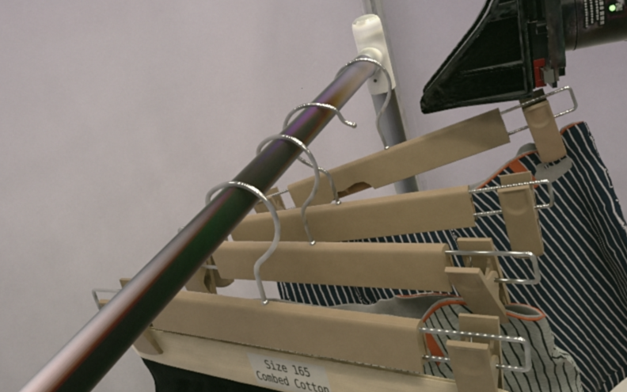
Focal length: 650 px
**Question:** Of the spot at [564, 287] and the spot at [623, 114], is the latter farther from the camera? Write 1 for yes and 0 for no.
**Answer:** 1

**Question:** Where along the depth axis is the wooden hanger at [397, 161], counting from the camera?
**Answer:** About 53.5 centimetres

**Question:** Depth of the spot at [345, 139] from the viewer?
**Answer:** About 109.3 centimetres

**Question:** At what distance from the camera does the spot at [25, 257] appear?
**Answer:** About 60.9 centimetres

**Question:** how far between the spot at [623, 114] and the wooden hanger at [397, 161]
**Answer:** About 64.3 centimetres

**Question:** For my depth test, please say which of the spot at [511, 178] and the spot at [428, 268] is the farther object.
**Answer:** The spot at [511, 178]

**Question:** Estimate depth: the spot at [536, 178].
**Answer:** About 52.7 centimetres

